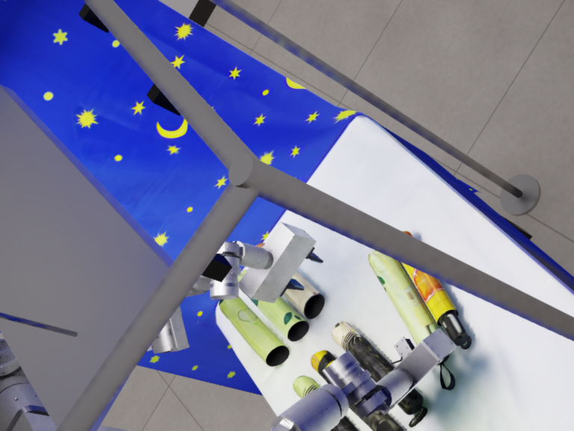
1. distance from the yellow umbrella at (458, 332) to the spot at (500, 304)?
0.84 m
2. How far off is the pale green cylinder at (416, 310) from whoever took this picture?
1.67 m
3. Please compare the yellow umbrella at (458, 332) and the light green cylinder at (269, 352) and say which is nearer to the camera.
the yellow umbrella
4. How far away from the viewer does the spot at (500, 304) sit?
0.79 m
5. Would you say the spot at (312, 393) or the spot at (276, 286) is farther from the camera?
the spot at (276, 286)
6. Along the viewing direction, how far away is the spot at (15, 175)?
1.27 m
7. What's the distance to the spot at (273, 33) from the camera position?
1.80 m
